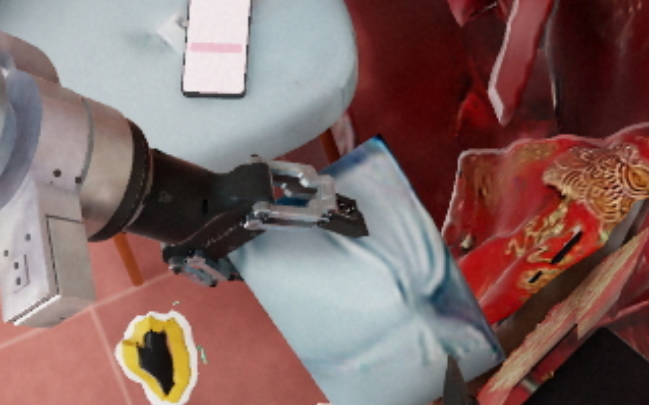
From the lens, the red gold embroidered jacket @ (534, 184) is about 92.4 cm away.
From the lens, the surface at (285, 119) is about 138.5 cm away.
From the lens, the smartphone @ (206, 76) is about 138.2 cm away.
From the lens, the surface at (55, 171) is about 50.0 cm away.
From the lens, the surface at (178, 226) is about 57.1 cm away.
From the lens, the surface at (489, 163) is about 103.6 cm away.
